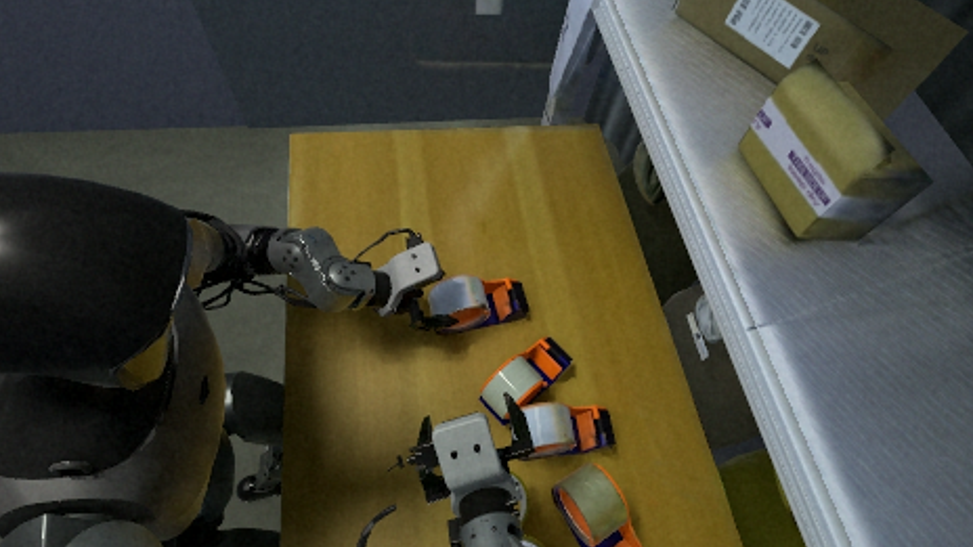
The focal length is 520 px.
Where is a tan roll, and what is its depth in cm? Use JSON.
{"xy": [588, 483], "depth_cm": 65.0}
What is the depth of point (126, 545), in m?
0.359
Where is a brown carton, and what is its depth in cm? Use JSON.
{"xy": [799, 5], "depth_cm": 72.6}
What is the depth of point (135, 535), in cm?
36.8
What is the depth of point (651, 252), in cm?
118.9
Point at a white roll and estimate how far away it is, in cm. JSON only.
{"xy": [441, 294], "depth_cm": 75.2}
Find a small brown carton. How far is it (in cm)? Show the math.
Location: (848, 195)
Edge pixels: (769, 98), (878, 224)
Apparent span = √((878 − 769)² + (224 − 98)²) = 167 px
Actual span ≈ 20.3 cm
Distance from the camera = focal length × actual span ÷ apparent span = 520 × 20.3 ÷ 167 = 63.2 cm
